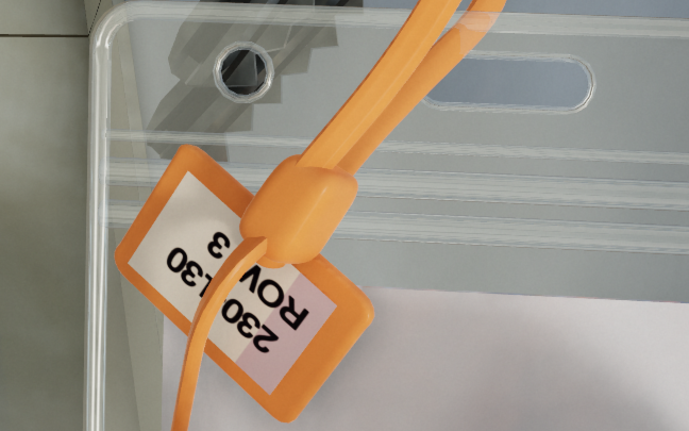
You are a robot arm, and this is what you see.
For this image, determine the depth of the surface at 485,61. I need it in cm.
Around 48.9 cm.
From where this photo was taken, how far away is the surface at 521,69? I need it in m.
Its depth is about 0.464 m.
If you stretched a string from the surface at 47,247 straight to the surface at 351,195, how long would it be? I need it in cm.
My estimate is 99.1 cm.
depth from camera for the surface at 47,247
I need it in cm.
About 105.4 cm from the camera.
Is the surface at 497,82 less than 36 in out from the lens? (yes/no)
Yes.
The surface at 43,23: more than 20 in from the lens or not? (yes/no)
Yes.
